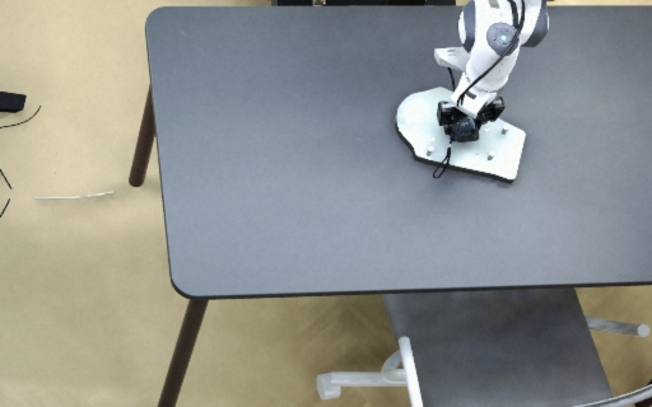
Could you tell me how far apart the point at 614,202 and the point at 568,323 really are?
1 foot
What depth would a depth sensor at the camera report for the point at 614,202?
15 feet
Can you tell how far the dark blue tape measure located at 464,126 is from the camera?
15 feet
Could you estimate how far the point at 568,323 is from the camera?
15 feet
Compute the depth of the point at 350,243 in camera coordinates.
14 feet
